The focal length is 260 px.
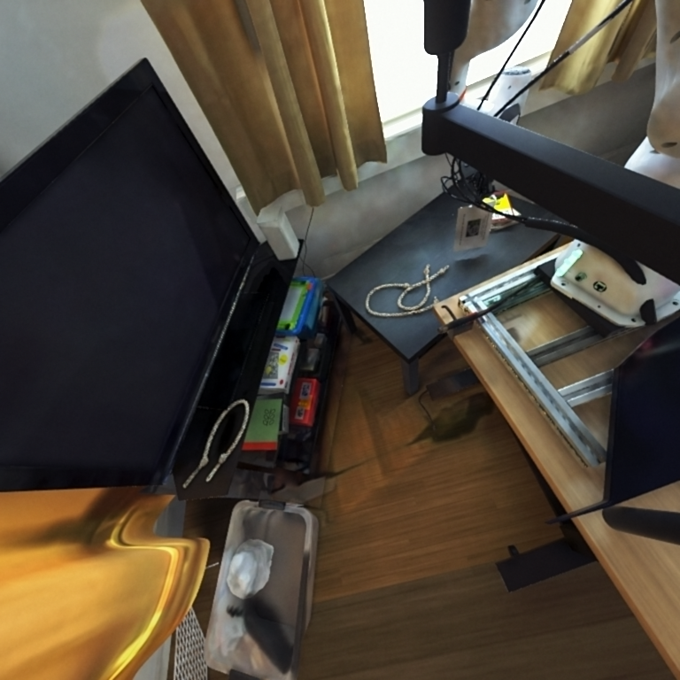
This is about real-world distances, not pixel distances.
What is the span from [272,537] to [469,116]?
1.500 m

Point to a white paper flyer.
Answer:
(472, 226)

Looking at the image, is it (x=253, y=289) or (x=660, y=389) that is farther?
(x=253, y=289)

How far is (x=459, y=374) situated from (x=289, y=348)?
807mm

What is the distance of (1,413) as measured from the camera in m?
0.461

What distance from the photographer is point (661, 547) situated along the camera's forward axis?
1.304ft

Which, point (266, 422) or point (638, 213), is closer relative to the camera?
point (638, 213)

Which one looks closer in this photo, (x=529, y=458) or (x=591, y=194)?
(x=591, y=194)

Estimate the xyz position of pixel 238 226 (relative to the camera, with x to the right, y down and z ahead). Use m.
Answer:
(-0.421, -0.473, 1.072)

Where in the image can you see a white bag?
(257, 562)

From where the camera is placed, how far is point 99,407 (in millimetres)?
609

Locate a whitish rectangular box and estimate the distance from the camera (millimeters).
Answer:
[284,240], 1121 millimeters

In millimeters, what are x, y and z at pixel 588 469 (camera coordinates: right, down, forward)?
(445, 233, 462)

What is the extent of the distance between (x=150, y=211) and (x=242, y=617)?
1.470 meters

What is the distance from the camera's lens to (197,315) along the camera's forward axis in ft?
2.897

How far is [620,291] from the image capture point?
486 millimetres

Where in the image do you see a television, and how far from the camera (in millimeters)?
(157, 261), 733 millimeters

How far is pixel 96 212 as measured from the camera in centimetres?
58.7

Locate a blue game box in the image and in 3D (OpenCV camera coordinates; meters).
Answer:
[310,319], at (-0.142, -0.100, 1.235)

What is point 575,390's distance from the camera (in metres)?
0.493

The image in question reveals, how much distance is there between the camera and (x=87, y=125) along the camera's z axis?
1.831 feet

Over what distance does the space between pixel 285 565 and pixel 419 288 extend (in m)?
1.310
